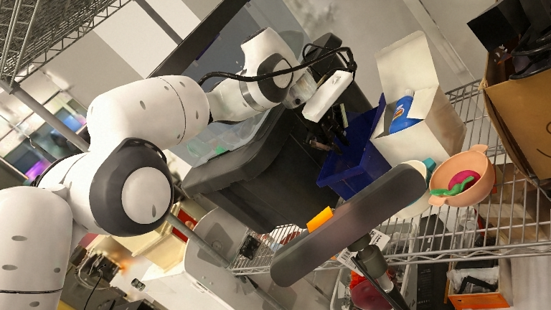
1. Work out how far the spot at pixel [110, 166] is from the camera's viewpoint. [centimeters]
46.0 cm.
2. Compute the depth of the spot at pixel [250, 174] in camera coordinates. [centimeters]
93.2 cm.
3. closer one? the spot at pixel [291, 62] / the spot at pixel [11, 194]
The spot at pixel [11, 194].
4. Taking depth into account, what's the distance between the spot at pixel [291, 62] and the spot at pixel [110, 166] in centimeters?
48.9 cm.
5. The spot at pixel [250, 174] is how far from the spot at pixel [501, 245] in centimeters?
52.5 cm.
